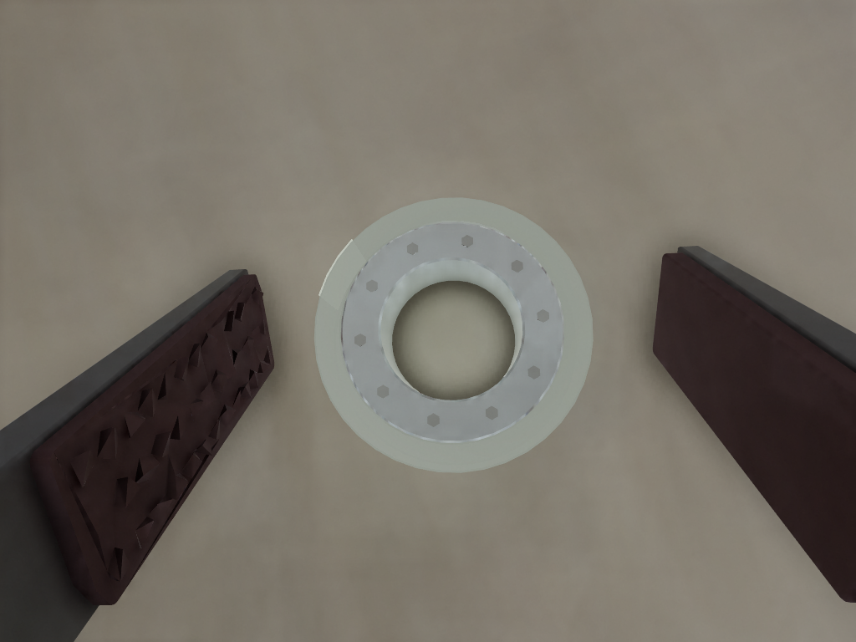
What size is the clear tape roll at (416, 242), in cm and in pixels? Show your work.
Physical size ≈ 5.0 cm
Opposite edges: (329, 397), (578, 272)
Size in the image = √((578 - 329)² + (397 - 272)²) = 279 px
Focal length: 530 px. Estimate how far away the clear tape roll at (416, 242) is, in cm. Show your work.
Depth = focal length · physical size / size in the image = 530 · 5.0 / 279 = 9.5 cm
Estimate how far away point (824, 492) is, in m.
0.052
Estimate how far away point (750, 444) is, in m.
0.065
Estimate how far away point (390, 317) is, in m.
0.104
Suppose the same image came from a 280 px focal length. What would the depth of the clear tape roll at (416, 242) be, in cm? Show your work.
Depth = focal length · physical size / size in the image = 280 · 5.0 / 279 = 5.0 cm
